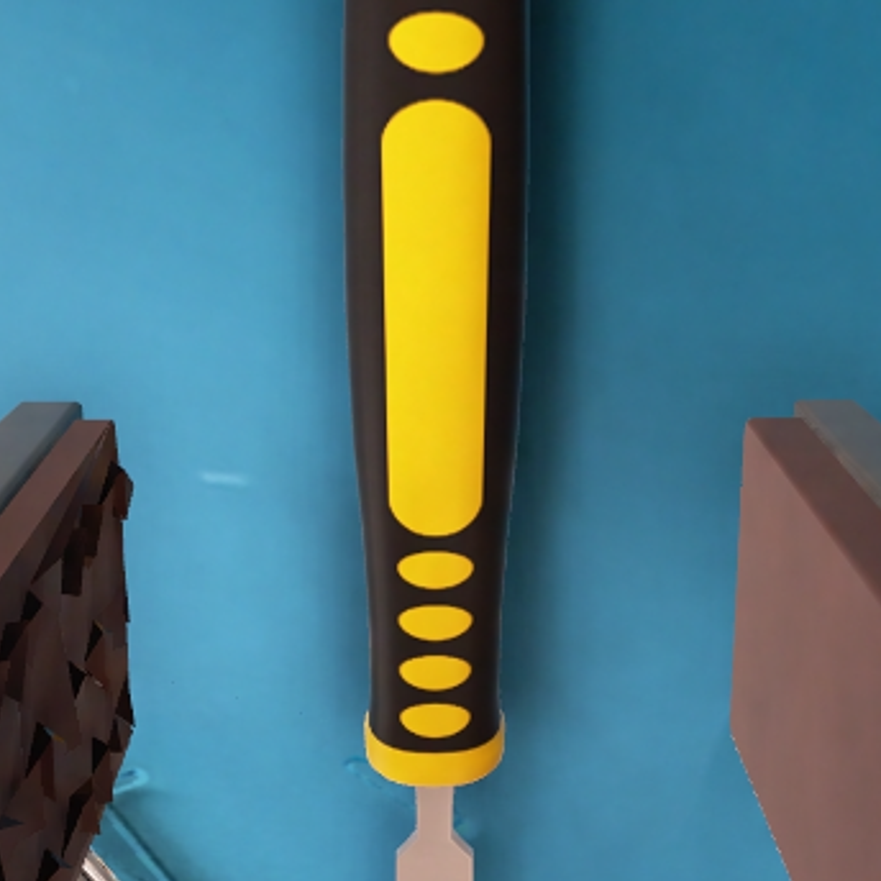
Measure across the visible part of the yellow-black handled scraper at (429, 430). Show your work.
Real span ≈ 1.1 cm
Edges: (351, 430), (516, 430)
Span in the image = 516 - 351 = 165 px
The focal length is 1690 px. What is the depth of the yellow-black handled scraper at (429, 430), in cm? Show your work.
Distance from the camera = focal length · real span / span in the image = 1690 · 1.1 / 165 = 11.3 cm
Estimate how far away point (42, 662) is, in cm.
7.5
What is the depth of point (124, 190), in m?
0.107
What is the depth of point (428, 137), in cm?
9.6
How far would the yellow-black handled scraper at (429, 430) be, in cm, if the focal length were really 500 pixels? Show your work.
Distance from the camera = focal length · real span / span in the image = 500 · 1.1 / 165 = 3.3 cm
